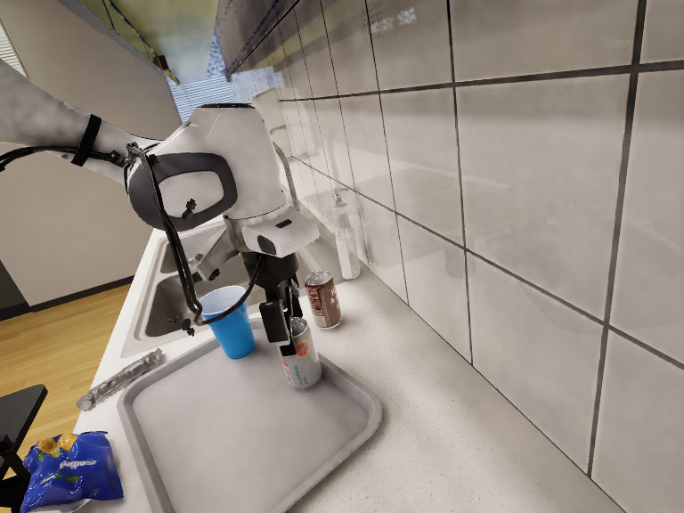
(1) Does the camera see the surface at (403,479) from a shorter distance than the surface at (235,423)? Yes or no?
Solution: Yes
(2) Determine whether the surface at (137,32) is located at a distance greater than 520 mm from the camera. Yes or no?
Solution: Yes
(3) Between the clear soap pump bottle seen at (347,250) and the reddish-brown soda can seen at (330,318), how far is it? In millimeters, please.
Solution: 187
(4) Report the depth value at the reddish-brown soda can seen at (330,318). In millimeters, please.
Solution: 744
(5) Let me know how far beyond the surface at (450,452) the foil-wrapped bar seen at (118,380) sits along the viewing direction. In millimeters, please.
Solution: 245
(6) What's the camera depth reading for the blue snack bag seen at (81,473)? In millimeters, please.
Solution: 497
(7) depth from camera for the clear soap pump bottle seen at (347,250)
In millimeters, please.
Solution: 871
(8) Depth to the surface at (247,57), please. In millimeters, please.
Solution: 1786
